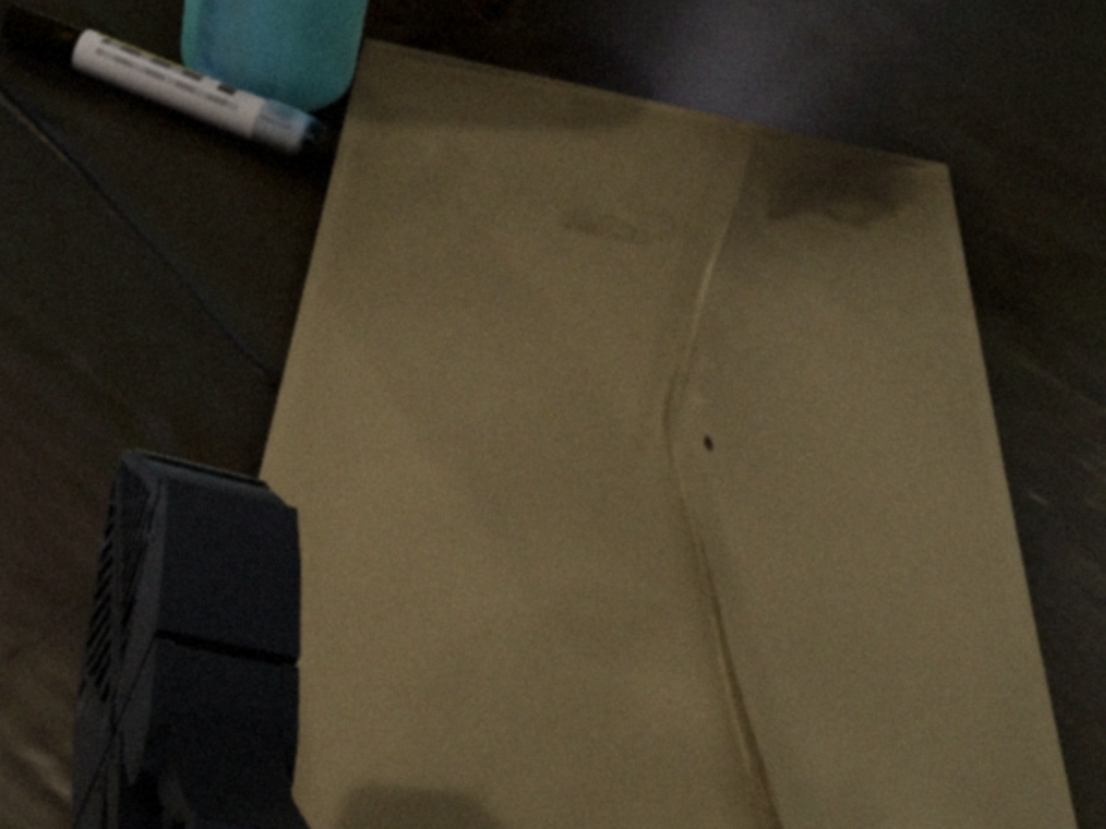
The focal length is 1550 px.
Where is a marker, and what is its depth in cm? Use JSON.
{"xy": [144, 78], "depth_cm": 58.3}
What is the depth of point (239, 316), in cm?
52.8
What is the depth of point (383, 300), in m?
0.540
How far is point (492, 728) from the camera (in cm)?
43.1
